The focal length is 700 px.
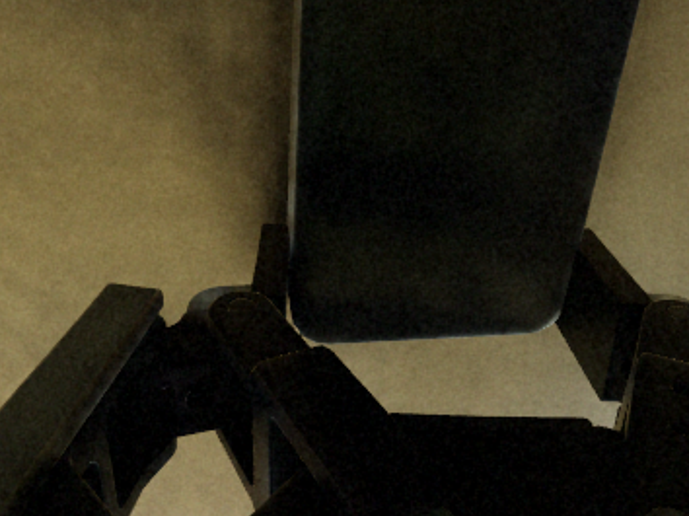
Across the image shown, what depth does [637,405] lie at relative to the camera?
0.309 ft

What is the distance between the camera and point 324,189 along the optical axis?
0.450 ft

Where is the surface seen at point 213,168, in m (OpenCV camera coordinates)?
(-0.030, -0.020, 0.157)

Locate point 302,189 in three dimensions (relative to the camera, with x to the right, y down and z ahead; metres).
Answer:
(-0.008, -0.013, 0.137)

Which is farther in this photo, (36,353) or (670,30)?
(36,353)

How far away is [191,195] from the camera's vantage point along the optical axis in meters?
0.16

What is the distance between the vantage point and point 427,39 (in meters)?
0.12

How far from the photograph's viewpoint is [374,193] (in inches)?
5.48

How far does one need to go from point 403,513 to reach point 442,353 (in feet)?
0.40

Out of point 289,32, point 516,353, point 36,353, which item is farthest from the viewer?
point 516,353

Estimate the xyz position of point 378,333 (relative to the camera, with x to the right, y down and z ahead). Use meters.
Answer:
(0.008, 0.017, 0.159)

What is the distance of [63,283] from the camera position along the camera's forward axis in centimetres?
16.7

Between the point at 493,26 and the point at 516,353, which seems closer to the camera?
the point at 493,26

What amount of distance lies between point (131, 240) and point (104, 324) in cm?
5.9

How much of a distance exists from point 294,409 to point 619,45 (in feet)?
0.29

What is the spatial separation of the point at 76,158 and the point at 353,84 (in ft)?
0.22

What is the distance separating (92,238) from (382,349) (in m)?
0.08

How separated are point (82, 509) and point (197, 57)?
3.74 inches

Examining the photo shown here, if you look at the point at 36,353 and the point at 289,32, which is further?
the point at 36,353

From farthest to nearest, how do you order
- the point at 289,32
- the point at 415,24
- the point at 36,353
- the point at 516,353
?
the point at 516,353
the point at 36,353
the point at 289,32
the point at 415,24

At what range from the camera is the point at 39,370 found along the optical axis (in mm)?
96

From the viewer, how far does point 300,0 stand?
122mm

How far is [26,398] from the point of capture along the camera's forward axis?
0.09 meters
